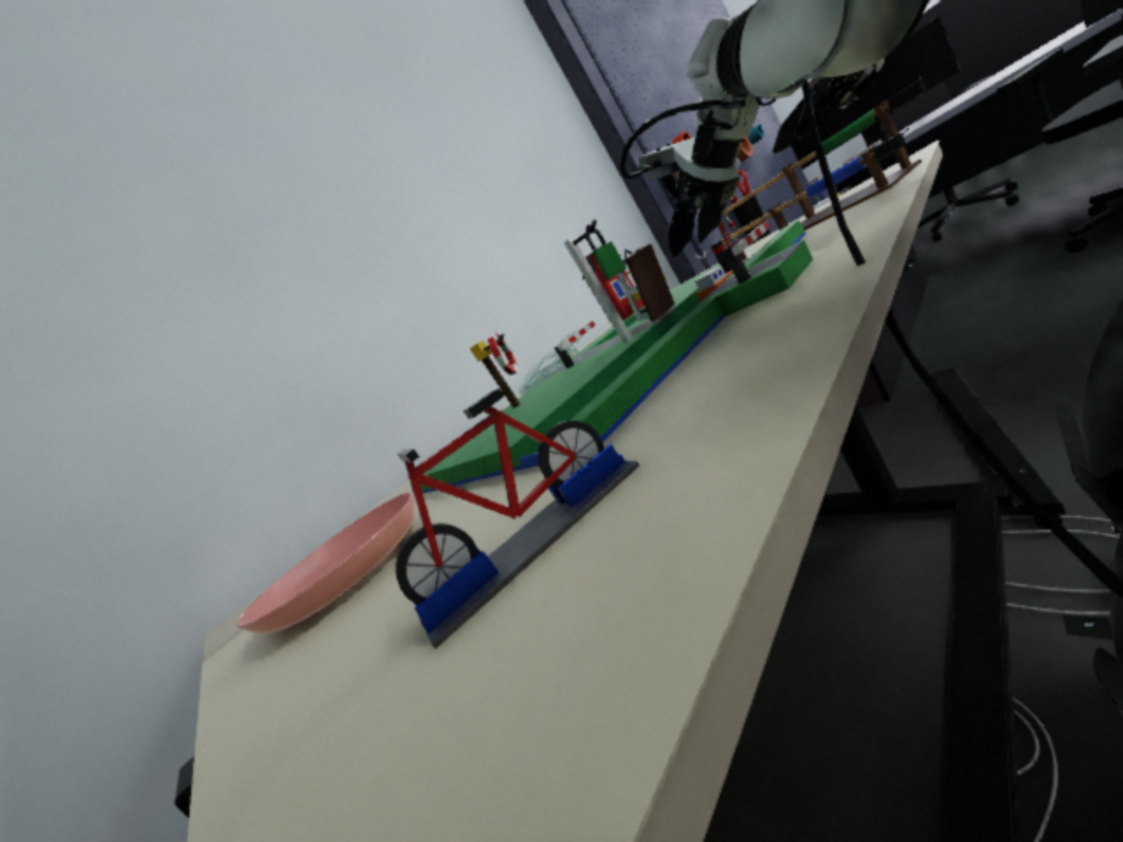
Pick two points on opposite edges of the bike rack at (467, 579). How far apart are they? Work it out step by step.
Real span: about 14.6 cm
Opposite edges: (424, 627), (621, 456)
Apparent span = sqrt((621 - 424)^2 + (627 - 456)^2) = 261 px
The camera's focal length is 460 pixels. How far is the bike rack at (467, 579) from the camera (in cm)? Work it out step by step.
Depth = focal length * real span / apparent span = 460 * 14.6 / 261 = 25.7 cm
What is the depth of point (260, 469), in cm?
76.1
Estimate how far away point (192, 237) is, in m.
0.774
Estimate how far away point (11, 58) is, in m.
0.684
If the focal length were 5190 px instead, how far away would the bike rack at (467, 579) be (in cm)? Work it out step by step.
Depth = focal length * real span / apparent span = 5190 * 14.6 / 261 = 290.3 cm
